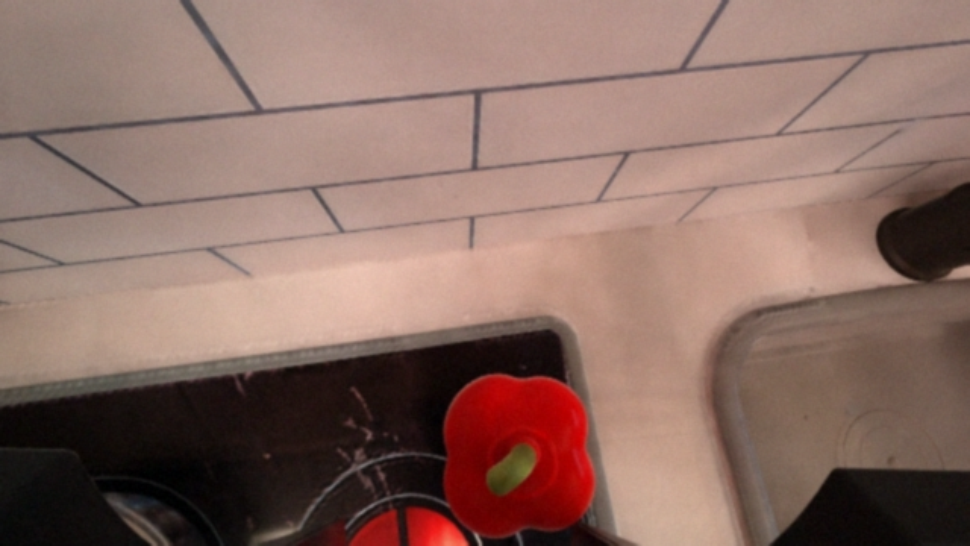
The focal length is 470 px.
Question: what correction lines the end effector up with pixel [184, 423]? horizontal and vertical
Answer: 11.0 cm to the left / 0.6 cm up

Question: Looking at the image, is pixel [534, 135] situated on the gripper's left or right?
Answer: right

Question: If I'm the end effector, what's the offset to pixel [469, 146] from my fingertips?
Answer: 0.4 cm to the right / 11.4 cm up / 3.0 cm forward

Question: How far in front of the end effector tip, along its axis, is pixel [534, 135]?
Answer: 3.0 cm

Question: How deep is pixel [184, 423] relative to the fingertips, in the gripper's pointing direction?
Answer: 4.5 cm

